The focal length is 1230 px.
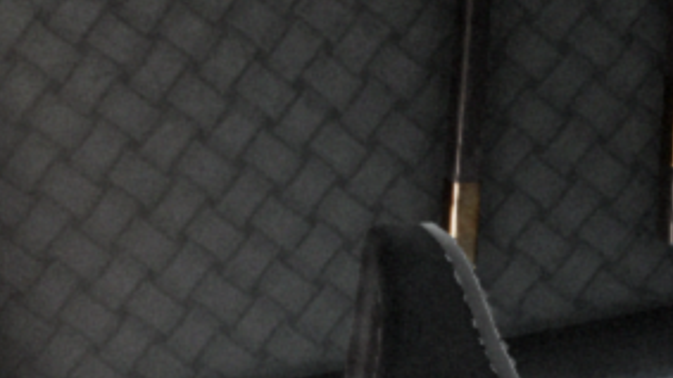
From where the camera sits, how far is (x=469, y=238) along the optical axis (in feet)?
0.887

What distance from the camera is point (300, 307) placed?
273mm

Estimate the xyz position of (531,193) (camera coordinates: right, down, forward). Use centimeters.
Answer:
(4.3, 0.1, 27.9)

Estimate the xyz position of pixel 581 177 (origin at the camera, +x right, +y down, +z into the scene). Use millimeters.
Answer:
(54, -3, 280)

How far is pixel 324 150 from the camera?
26.6 cm

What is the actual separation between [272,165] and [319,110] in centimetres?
1.5

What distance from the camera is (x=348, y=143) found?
26.7 cm

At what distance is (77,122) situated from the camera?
0.253 m

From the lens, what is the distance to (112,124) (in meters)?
0.255

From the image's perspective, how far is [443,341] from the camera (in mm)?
92

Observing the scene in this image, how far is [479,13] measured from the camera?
0.852 ft

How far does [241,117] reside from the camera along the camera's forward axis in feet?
0.855

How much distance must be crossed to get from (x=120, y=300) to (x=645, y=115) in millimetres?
122

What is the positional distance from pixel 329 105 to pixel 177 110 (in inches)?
1.29

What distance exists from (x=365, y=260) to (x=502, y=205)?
0.545ft

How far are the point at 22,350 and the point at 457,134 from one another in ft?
0.343

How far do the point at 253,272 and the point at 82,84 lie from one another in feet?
0.183

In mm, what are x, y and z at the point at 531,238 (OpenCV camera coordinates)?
(43, 11, 281)
